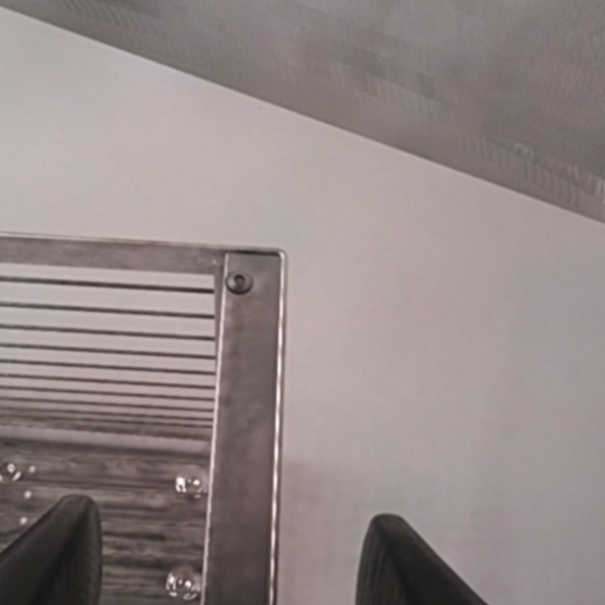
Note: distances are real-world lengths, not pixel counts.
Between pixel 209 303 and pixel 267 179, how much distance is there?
0.095m

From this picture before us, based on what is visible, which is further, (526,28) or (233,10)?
(233,10)

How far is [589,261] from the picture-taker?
0.452 meters

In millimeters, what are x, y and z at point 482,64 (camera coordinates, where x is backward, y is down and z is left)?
(-494, -166, -125)

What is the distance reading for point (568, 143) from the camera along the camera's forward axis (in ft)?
1.719

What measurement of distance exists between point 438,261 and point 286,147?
12.3cm

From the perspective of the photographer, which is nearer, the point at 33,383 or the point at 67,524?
the point at 67,524

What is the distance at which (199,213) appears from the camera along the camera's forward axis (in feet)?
1.356

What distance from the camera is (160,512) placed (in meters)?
0.337

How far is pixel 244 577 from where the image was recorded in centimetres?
13.1

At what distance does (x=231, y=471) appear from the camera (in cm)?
13.9

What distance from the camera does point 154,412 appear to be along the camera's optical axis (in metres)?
0.359

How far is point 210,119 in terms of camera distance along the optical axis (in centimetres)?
44.2

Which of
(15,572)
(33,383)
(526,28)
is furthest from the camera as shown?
(526,28)

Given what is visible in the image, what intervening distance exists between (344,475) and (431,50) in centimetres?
31.1

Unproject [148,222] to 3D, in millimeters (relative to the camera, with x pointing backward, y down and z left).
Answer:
(-404, -49, 94)

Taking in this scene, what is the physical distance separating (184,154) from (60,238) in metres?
0.284
